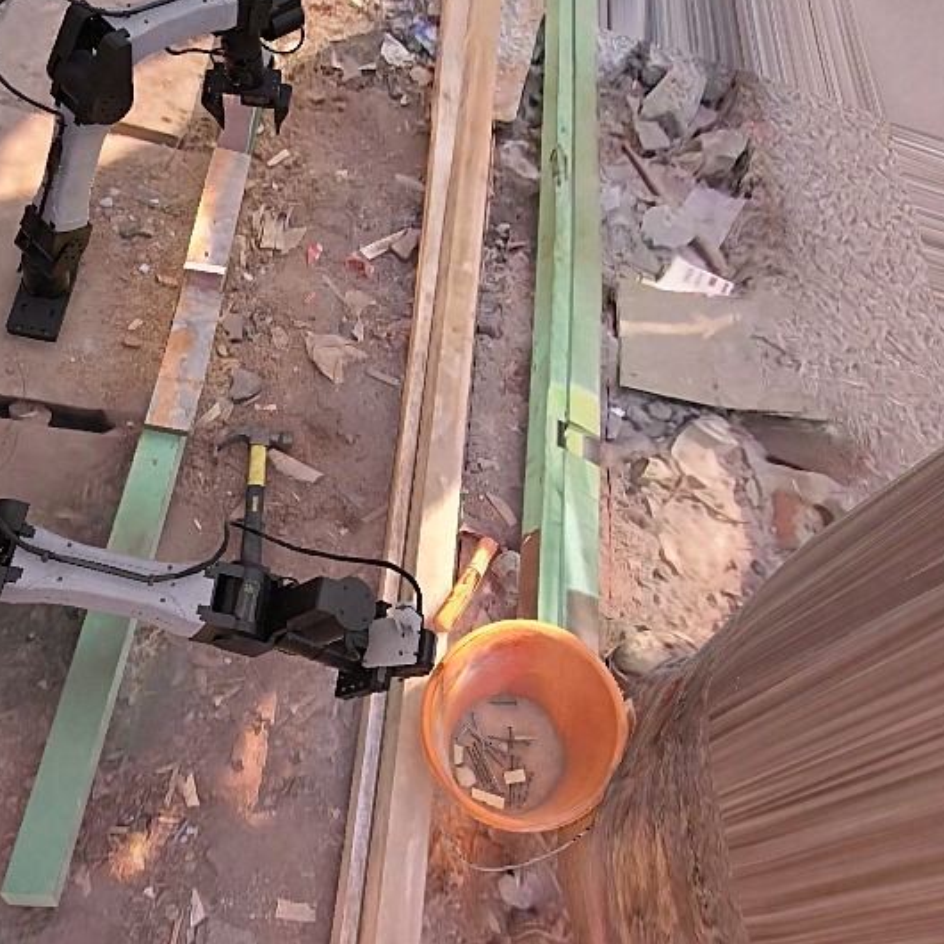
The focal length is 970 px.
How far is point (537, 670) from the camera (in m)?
1.323
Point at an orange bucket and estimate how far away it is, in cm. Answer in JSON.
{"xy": [545, 659], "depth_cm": 130.5}
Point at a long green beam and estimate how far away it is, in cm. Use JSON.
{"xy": [50, 841], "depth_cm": 105.7}
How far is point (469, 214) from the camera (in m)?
1.742
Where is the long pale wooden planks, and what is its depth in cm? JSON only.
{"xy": [449, 166], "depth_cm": 182.7}
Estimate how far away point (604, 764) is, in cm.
121.0
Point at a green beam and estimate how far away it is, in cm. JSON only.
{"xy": [569, 73], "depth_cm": 206.4}
